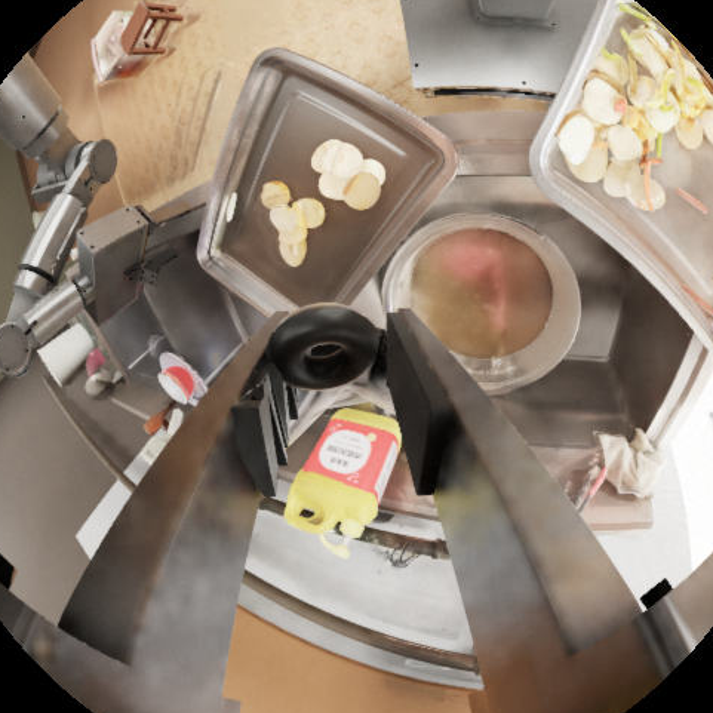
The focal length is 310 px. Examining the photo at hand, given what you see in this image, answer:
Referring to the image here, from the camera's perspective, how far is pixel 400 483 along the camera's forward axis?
55.2cm

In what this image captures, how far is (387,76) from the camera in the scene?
78.3 centimetres

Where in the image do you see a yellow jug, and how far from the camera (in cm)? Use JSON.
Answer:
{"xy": [335, 485], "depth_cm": 44.9}

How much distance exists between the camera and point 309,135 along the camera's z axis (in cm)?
28.3

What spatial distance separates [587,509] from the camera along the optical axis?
0.393m

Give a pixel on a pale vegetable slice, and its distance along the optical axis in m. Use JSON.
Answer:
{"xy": [583, 132], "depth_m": 0.161}

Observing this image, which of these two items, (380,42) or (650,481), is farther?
(380,42)

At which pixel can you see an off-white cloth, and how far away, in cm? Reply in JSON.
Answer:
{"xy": [629, 463], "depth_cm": 36.6}

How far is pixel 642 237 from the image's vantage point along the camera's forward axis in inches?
8.20

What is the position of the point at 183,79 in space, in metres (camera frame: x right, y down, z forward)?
(-0.902, -1.427, 0.947)

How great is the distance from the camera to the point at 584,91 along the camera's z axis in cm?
14.3

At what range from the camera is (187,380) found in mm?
730

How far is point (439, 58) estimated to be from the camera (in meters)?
0.441

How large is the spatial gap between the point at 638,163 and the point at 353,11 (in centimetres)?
121.7

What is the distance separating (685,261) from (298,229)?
0.481 meters

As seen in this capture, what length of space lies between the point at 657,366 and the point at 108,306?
84.4 cm

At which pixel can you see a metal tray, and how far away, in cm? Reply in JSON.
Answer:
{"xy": [289, 98], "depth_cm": 25.7}

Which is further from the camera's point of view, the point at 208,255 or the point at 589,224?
the point at 208,255

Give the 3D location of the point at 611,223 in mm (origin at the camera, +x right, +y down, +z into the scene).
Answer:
(244, -127, 204)

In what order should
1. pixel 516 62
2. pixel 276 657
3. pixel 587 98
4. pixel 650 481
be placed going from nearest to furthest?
1. pixel 587 98
2. pixel 276 657
3. pixel 650 481
4. pixel 516 62

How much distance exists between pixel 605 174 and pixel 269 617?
77.5 cm
